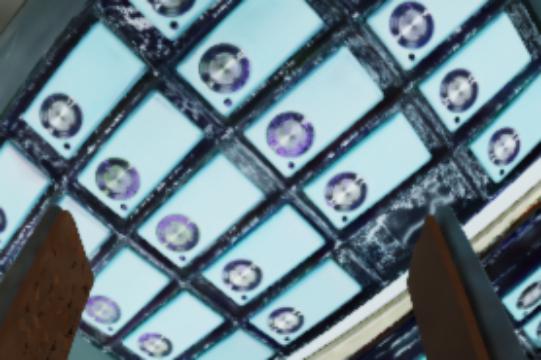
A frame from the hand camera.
Work out how far left or right the light cyan smartphone at (178, 0) is from the claw. (Unit: centimetres) Return JSON. Count left as positive.
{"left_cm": 6.3}
Work out how far left or right the black tray at (341, 10) is from the claw. (Unit: centimetres) Return JSON. Positive means left.
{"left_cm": -5.7}
Work out how far left or right point (232, 115) is from the claw. (Unit: centimetres) Return JSON. Positive means left.
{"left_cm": 2.6}
